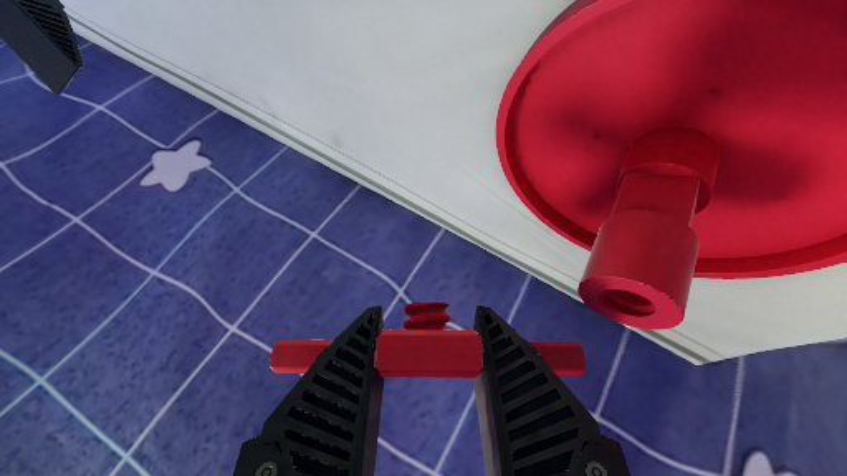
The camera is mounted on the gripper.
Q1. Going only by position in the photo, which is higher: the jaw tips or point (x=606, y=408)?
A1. The jaw tips.

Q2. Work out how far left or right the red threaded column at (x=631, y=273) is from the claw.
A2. 8.4cm right.

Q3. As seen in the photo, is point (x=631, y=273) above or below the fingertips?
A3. Above.

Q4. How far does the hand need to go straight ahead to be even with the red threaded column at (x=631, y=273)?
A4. 3.0cm.

